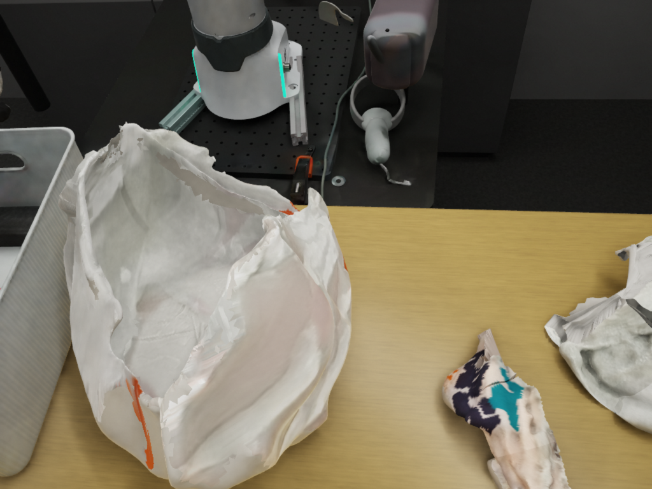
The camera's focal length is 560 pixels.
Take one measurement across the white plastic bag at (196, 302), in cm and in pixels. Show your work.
True size ~ 28.0 cm
Endpoints: (70, 316), (350, 287)
Apparent size = sqrt((350 - 70)**2 + (316 - 287)**2) = 281 px
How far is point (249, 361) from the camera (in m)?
0.456
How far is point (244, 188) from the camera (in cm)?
68.3
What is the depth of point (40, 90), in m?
1.007
